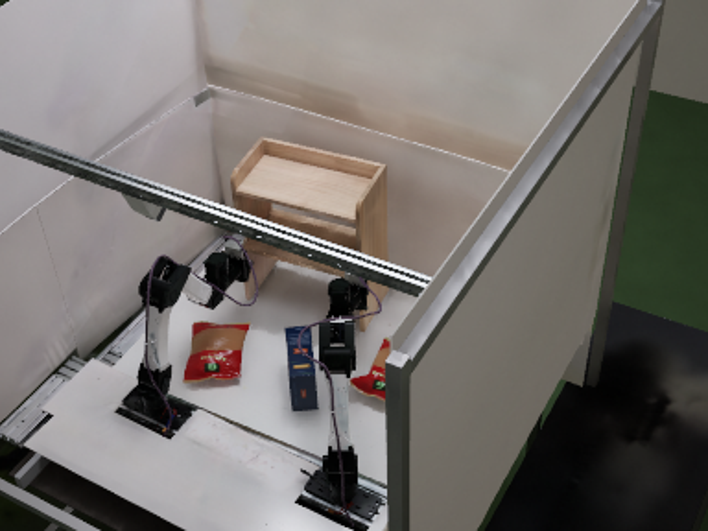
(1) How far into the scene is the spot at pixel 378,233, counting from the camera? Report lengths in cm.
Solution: approximately 312 centimetres
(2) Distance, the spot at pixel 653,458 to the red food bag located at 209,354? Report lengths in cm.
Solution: approximately 134 centimetres
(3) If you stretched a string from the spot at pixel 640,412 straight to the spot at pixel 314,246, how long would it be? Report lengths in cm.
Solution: approximately 177 centimetres
